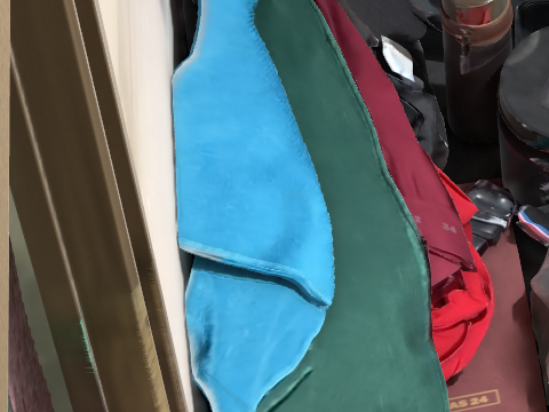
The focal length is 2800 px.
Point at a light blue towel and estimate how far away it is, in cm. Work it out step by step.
Position in the image: (254, 171)
Endpoints: (177, 208), (324, 200)
Span in the image = √((324 - 177)² + (208 - 200)²) = 147 px
True span ≈ 11.2 cm
Depth = focal length · true span / span in the image = 2800 · 11.2 / 147 = 213.3 cm
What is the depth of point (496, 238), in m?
2.143
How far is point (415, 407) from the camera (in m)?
2.006
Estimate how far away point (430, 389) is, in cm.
201.2
